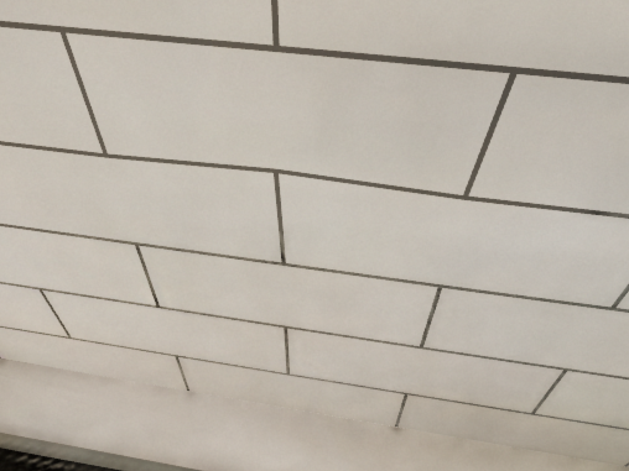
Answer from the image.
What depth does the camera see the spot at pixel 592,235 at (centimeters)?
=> It's roughly 16.2 cm from the lens.
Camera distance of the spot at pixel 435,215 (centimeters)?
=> 16.6 cm or so.
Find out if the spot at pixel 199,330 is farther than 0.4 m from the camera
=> no
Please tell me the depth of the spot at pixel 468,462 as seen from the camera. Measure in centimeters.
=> Roughly 25.9 cm.
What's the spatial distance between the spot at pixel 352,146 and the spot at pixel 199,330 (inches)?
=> Close to 4.5 in.
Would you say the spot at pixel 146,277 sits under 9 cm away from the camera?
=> no
